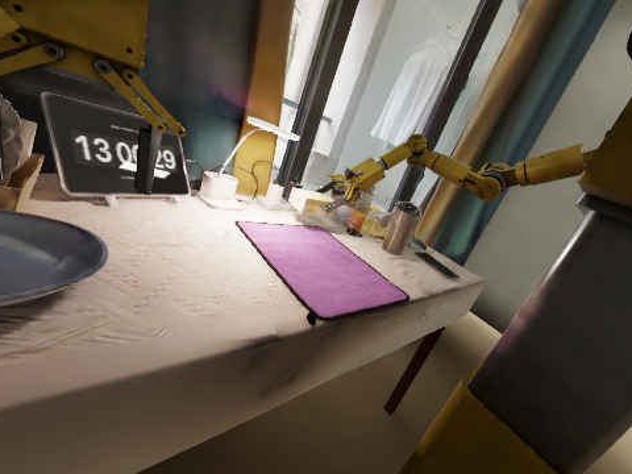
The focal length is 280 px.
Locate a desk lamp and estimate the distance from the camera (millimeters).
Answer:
[216,186], 794 millimeters

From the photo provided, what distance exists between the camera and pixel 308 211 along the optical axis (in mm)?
830

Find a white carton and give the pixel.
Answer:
[25,128]

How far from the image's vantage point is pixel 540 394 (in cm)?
30.1

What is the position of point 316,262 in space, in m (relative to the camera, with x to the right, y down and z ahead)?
(0.014, 0.060, 0.667)

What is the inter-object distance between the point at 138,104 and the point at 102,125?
415 mm

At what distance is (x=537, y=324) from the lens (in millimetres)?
305

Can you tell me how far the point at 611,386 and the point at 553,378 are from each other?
5.1cm

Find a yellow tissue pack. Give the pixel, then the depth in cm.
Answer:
[306,196], 81.5 cm

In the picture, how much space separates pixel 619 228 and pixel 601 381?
0.550 ft

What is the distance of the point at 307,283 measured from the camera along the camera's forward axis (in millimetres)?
566

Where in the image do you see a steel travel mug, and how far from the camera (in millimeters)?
[396, 224], 848 millimeters

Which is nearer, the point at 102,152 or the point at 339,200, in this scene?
the point at 102,152

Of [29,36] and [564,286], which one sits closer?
[29,36]

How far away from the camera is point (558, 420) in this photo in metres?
0.286

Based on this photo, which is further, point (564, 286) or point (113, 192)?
point (113, 192)

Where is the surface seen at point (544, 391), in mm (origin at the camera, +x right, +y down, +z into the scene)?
(282, 188, 298)

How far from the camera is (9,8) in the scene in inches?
8.91

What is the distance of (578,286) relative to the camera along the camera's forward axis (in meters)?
0.275

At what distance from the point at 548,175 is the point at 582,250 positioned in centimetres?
55.0

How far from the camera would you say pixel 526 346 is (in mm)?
314
